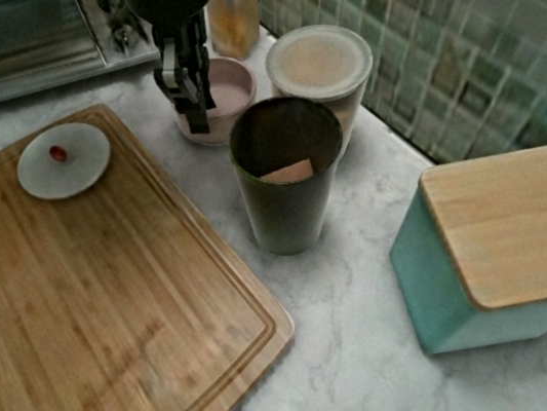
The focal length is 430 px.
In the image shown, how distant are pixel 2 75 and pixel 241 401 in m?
0.497

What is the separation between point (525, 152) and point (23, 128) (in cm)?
59.5

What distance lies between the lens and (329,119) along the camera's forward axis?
1.207 ft

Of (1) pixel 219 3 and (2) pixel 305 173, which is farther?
(1) pixel 219 3

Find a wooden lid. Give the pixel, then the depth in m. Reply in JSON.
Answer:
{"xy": [486, 231], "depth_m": 0.320}

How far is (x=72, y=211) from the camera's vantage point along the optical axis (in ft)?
1.604

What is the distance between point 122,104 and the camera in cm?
59.9

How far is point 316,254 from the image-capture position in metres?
0.472

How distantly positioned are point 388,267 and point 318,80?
0.204m

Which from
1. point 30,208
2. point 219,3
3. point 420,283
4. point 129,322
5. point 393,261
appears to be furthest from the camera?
point 219,3

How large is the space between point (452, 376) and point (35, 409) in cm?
37.9

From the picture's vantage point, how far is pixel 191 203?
1.599 ft

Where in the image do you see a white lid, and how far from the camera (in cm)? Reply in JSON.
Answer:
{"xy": [86, 158], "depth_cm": 51.4}

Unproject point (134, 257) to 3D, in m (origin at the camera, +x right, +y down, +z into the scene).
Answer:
(-0.147, 0.055, 0.456)

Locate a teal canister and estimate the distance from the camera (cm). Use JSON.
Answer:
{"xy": [455, 328], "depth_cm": 34.5}

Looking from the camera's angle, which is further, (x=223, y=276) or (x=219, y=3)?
(x=219, y=3)

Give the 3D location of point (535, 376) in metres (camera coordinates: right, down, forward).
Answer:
(0.235, 0.154, 0.403)

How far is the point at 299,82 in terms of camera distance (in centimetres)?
41.6

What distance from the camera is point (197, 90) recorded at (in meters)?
0.418

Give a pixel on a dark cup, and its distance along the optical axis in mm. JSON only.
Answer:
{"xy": [290, 210], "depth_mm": 368}

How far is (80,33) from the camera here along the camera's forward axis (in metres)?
0.542
